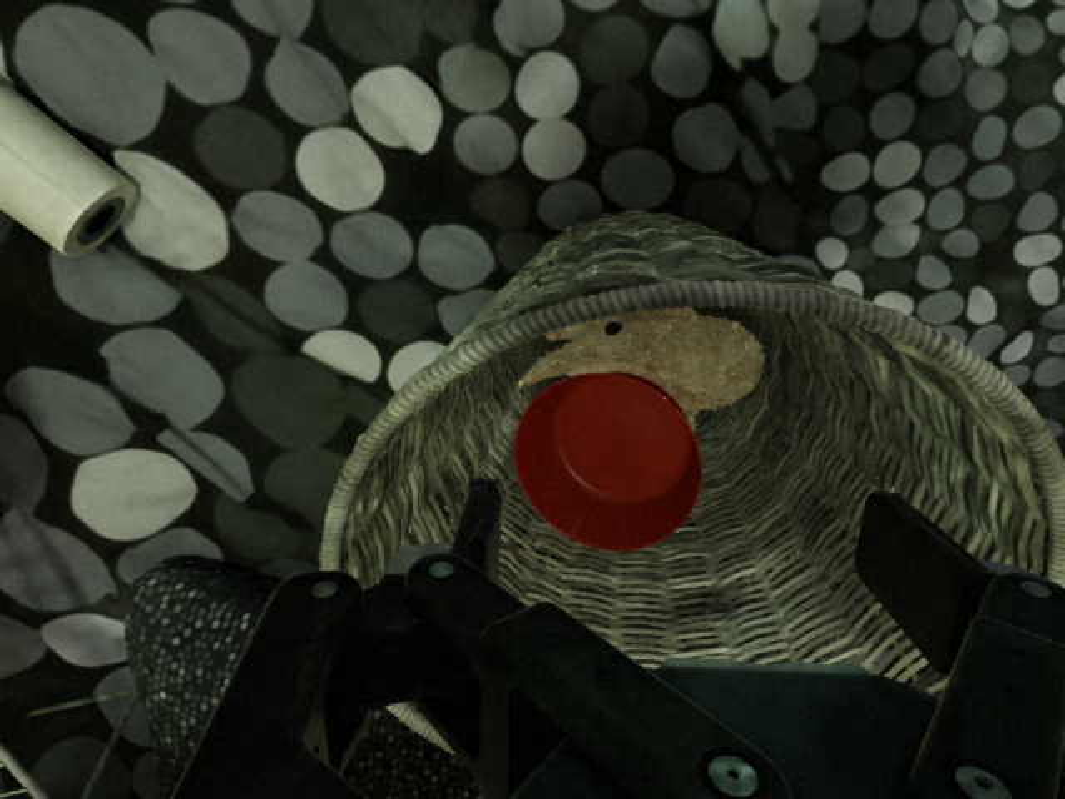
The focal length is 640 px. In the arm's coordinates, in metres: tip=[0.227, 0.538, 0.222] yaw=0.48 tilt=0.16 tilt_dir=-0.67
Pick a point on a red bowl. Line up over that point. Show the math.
Red bowl: at (606, 490)
Going straight down, the gripper lands at: (573, 259)
Error right in the picture ≈ 0.029 m
Error up in the picture ≈ -0.159 m
Picture right, in the arm's axes = (cos(yaw), sin(yaw)) = (cos(0.48), sin(0.48)) = (0.887, 0.462)
Picture up, in the arm's axes = (-sin(yaw), cos(yaw)) = (-0.462, 0.887)
Move = error right × picture right + error up × picture up = 0.029 × (0.887, 0.462) + (-0.159) × (-0.462, 0.887) = (0.099, -0.128) m
Target = tip + move = (0.227, 0.538) + (0.099, -0.128) = (0.326, 0.410) m
Length of the move = √(0.099² + (-0.128)²) = 0.162 m
Lined up already (within 0.02 m)? 0.162 ≥ 0.02, so no
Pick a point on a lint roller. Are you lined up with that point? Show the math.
Lint roller: at (67, 208)
Going straight down, the gripper lands at: (573, 259)
Error right in the picture ≈ -0.298 m
Error up in the picture ≈ 0.025 m
Picture right, in the arm's axes = (cos(yaw), sin(yaw)) = (cos(0.48), sin(0.48)) = (0.887, 0.462)
Picture up, in the arm's axes = (-sin(yaw), cos(yaw)) = (-0.462, 0.887)
Move = error right × picture right + error up × picture up = -0.298 × (0.887, 0.462) + 0.025 × (-0.462, 0.887) = (-0.276, -0.116) m
Target = tip + move = (0.227, 0.538) + (-0.276, -0.116) = (-0.049, 0.422) m
Length of the move = √((-0.276)² + (-0.116)²) = 0.299 m
Lined up (within 0.02 m)? 0.299 ≥ 0.02, so no
